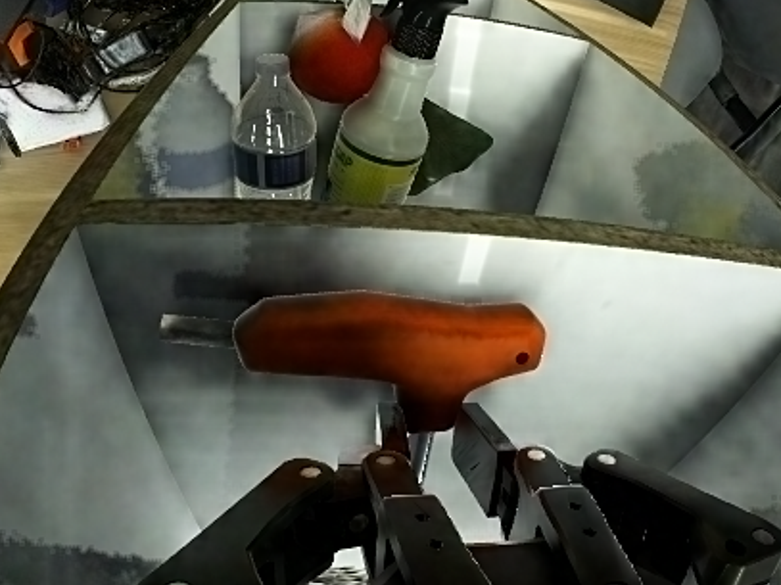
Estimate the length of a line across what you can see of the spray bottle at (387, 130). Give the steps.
True size: about 6.6 cm
Edge pixels: (341, 117), (427, 141)
Size in pixels = sqrt((427 - 341)^2 + (141 - 117)^2) = 89 px
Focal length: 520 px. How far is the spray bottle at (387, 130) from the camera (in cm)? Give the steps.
Depth = focal length * true size / size in pixels = 520 * 6.6 / 89 = 38.6 cm
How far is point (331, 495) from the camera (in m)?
0.114
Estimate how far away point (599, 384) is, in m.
0.197
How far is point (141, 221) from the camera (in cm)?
13.0
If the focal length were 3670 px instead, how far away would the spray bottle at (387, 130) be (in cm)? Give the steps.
Depth = focal length * true size / size in pixels = 3670 * 6.6 / 89 = 272.2 cm
